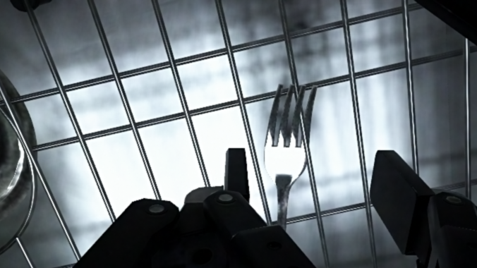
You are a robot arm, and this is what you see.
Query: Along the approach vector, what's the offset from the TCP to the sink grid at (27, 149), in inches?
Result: approx. 2.0 in
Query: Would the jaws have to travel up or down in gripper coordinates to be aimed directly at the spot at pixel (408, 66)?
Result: up
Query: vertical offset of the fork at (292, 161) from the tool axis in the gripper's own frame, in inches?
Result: down by 0.8 in
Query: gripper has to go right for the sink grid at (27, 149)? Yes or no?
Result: no
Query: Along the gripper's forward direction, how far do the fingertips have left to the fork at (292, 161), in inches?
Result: approx. 2.1 in
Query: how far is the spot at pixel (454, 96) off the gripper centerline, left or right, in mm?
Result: right by 94 mm
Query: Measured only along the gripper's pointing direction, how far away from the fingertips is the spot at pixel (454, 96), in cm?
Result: approx. 7.8 cm
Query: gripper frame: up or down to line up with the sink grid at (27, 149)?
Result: down
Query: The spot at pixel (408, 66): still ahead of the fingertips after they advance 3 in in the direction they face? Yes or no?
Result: no
